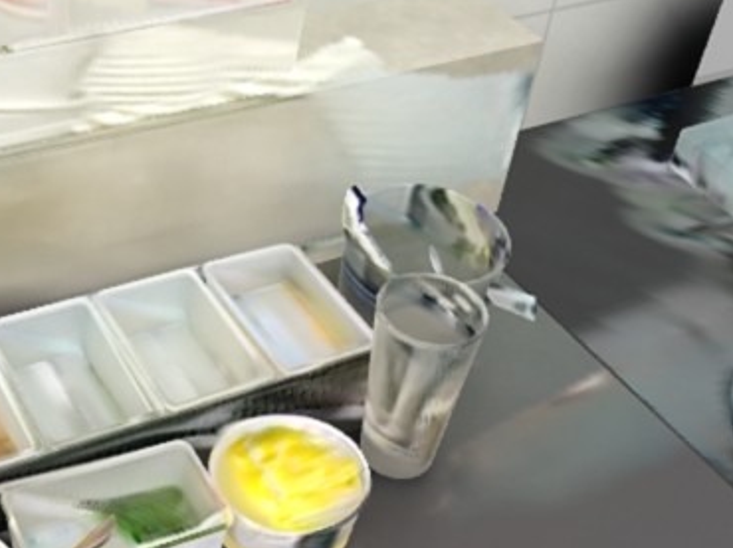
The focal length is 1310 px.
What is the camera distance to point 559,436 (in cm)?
107.6

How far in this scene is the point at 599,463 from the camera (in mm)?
1058

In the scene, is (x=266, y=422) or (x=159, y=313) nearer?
(x=266, y=422)

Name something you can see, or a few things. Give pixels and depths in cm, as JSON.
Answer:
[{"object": "tall glass", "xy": [426, 345], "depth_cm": 90.7}]

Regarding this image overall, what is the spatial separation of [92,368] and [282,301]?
17.2 centimetres

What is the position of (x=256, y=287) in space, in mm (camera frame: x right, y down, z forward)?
(-91, 12, 1083)

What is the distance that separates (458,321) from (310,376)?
0.385 ft

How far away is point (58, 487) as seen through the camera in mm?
879

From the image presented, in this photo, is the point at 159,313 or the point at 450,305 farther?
the point at 159,313

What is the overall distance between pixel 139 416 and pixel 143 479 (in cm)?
5.0

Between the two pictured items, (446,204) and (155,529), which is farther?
(446,204)

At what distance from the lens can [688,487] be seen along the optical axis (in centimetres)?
105.3

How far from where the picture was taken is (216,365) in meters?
1.02

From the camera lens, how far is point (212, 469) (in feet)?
3.00

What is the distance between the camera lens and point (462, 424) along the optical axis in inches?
42.09

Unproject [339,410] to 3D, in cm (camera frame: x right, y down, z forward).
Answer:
(-2.1, 10.6, 101.4)

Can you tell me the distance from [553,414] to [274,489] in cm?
28.0

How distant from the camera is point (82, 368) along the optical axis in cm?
99.9
